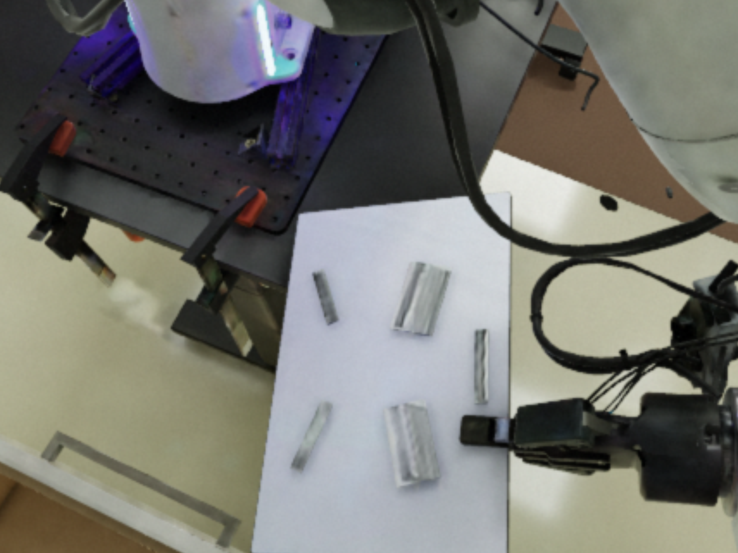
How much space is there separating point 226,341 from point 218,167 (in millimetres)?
720

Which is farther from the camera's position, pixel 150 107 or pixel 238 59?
pixel 150 107

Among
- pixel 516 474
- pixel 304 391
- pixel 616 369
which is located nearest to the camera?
pixel 616 369

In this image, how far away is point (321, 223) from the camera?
65.2cm

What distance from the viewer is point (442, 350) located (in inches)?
21.90

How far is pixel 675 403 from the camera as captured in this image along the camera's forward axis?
1.504ft

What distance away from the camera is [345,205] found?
71.5cm

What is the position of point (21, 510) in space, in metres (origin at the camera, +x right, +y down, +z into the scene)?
(-0.426, 0.290, 0.892)

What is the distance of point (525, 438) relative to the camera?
470 millimetres

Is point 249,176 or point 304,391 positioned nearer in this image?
point 304,391

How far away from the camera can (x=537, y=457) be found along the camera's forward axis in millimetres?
505

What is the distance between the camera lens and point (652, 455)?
444 millimetres

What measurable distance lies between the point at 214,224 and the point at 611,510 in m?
0.990

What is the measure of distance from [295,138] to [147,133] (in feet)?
0.521

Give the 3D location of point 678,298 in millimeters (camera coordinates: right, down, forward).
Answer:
(654, 47, 1465)

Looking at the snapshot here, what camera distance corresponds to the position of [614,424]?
18.00 inches

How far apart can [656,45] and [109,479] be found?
1358 millimetres

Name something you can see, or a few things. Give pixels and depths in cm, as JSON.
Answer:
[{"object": "flat white board", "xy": [331, 467], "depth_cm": 54.5}]
